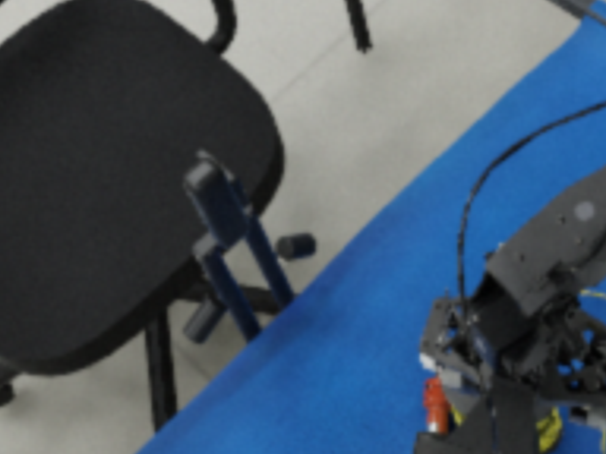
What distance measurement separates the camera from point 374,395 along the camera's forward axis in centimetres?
102.0

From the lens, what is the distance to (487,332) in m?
0.728

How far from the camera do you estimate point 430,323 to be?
32.45 inches

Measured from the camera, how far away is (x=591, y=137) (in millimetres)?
1099

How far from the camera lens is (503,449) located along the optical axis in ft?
2.380

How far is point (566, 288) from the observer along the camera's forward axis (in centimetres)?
68.2

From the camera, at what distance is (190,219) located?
144.3cm
